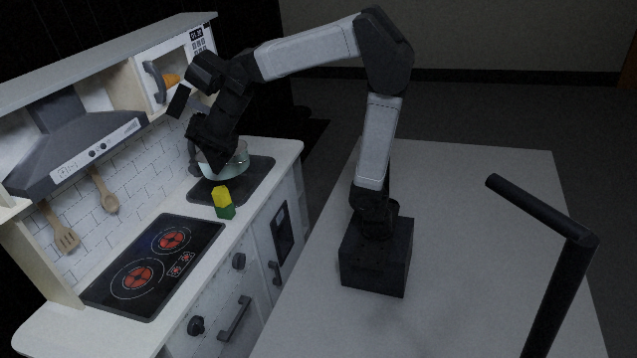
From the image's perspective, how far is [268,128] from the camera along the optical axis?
8.159 feet

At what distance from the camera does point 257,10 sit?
2180 mm

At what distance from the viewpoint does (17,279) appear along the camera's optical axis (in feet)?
4.587

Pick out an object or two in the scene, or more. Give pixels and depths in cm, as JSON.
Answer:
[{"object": "wooden spoon", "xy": [106, 199], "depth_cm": 81.0}, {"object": "yellow block", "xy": [223, 193], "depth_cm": 86.9}, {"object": "wooden slotted spatula", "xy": [61, 234], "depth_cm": 72.0}]

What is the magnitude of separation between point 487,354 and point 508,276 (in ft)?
0.670

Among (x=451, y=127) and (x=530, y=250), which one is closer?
(x=530, y=250)

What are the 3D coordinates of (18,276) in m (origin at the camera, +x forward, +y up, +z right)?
(1.391, -0.365, -1.116)

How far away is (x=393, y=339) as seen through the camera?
2.419 ft

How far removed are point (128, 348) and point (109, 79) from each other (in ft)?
1.739

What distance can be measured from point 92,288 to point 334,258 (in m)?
0.529

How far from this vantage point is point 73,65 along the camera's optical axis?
0.684m

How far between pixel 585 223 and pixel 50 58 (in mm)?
2194

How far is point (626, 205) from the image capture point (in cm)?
159.0

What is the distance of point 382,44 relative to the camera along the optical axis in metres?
0.538

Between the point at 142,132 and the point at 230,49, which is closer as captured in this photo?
the point at 142,132

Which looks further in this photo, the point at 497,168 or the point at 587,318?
the point at 497,168

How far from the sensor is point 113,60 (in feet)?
2.288

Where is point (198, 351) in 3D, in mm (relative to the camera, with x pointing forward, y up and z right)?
(780, -360, -250)
